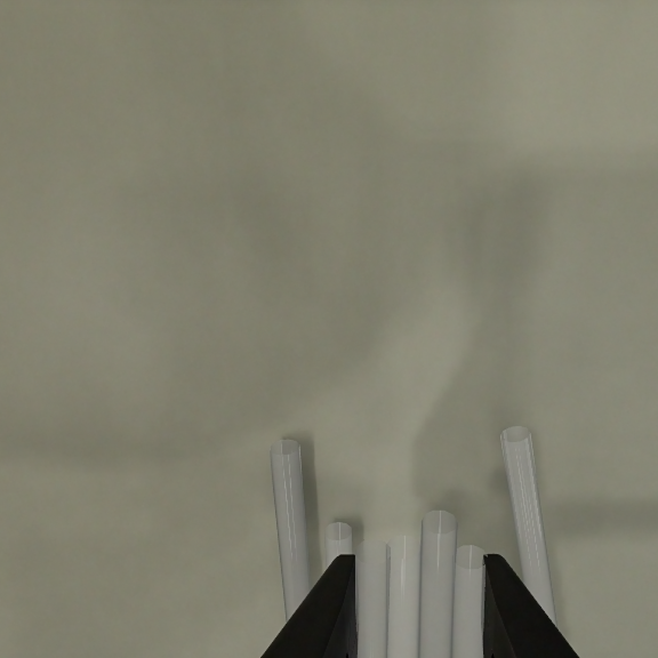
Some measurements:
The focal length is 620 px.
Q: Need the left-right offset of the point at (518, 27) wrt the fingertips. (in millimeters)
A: right 15 millimeters
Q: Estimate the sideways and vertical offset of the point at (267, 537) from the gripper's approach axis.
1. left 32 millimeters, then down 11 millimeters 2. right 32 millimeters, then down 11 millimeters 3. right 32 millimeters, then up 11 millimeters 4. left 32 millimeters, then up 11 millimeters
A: 1
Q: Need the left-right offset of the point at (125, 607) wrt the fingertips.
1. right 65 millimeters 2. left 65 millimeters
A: 2
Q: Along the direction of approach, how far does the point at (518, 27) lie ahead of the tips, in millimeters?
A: 27 millimeters
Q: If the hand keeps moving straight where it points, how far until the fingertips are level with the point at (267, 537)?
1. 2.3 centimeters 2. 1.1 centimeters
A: 1
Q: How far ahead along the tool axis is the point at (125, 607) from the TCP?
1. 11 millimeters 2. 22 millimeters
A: 2
